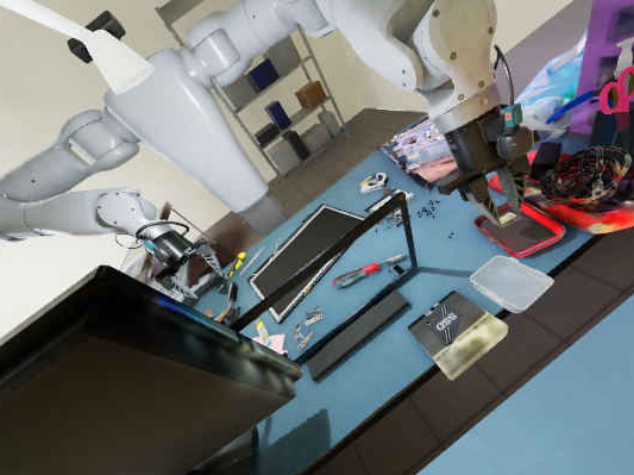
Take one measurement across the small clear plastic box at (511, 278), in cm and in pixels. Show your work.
True size ≈ 6.7 cm
Edge pixels: (497, 303), (520, 264)
Apparent size = √((520 − 497)² + (303 − 264)²) = 45 px
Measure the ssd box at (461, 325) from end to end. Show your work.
True size ≈ 9.7 cm
Edge pixels: (428, 354), (482, 309)
Apparent size = √((482 − 428)² + (354 − 309)²) = 70 px
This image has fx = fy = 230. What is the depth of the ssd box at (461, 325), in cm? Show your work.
Depth = focal length × true size ÷ apparent size = 230 × 9.7 ÷ 70 = 31.9 cm
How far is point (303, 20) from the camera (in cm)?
43.9
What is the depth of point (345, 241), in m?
0.260
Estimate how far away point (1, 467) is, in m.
0.184
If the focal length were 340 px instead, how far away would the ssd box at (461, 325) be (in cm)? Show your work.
Depth = focal length × true size ÷ apparent size = 340 × 9.7 ÷ 70 = 47.1 cm
